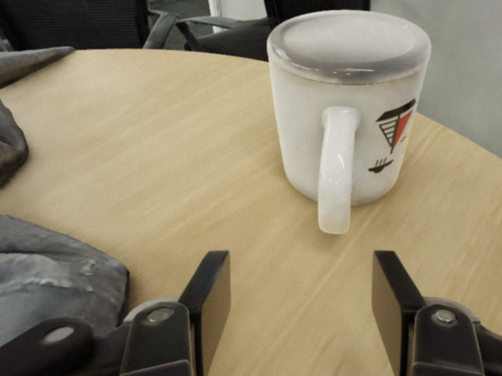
How much up or down, in end-effector terms, separates the jaws' aim from the white mug at 360,72? Answer in metres.
0.074 m up
How much up or down, in end-effector terms, separates the jaws' aim from the point at 366,353? Answer in metres.
0.059 m down
How much up or down, in end-effector terms, separates the jaws' aim from the point at 321,96? Answer in metres.
0.063 m up
Should the hand be moved left or right to match up with the white mug at 360,72?
right
The gripper needs to line up with the point at 321,96; what side-to-side move does that take? Answer in metres.
0.010 m to the right
The white mug at 360,72 — how far ahead of the fingertips along the approach axis? Answer in metres.
0.067 m
How far should I advance the hand so its fingertips are level with the point at 366,353? Answer in metres.
0.040 m
